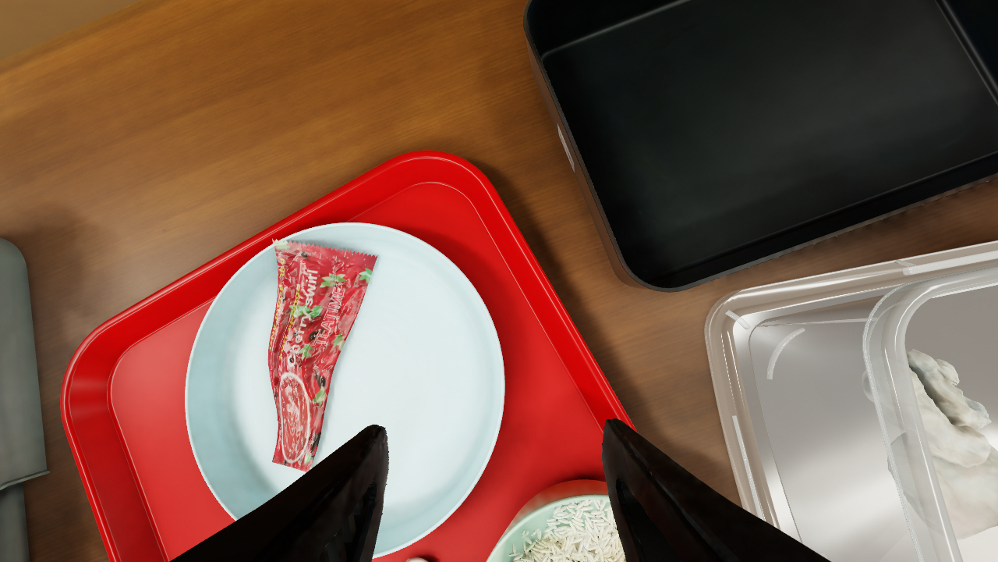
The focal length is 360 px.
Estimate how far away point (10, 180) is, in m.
0.266
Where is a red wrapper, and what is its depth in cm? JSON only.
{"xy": [316, 293], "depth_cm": 21.9}
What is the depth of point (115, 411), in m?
0.235
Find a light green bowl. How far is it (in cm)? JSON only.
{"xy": [574, 489], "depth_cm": 17.6}
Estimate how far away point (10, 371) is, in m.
0.235
